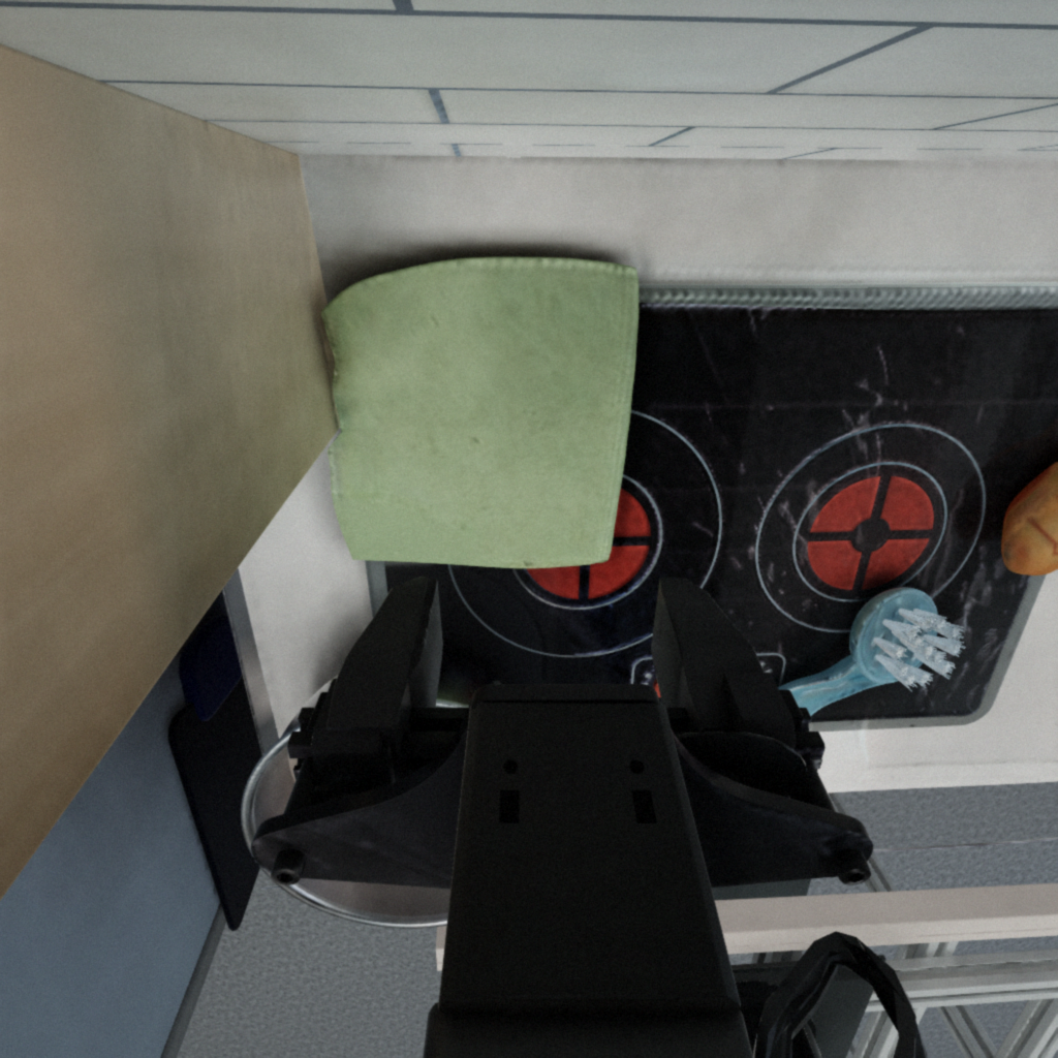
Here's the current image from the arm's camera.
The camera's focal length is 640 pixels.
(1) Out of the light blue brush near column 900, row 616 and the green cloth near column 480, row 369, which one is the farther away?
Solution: light blue brush
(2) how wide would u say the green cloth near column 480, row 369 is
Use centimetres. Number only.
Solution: 9.8
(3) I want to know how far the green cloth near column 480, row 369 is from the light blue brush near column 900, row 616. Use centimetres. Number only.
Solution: 19.0
